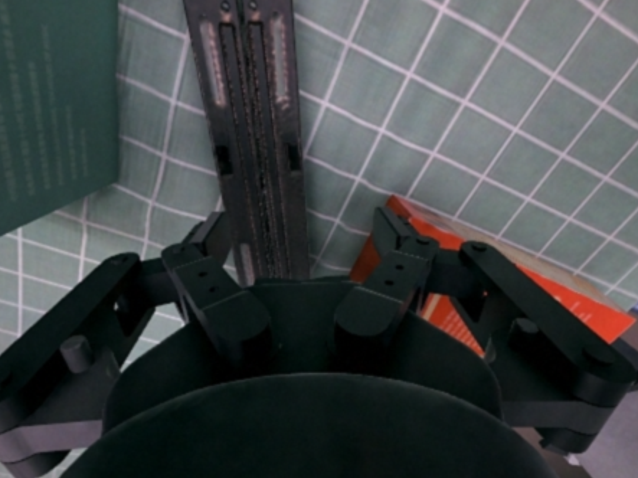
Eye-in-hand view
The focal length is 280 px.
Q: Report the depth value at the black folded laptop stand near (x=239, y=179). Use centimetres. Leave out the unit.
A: 19.8
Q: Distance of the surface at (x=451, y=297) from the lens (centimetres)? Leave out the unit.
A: 11.5
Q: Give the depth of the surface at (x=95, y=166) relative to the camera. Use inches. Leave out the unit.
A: 7.0
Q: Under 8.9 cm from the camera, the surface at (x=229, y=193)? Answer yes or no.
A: No.
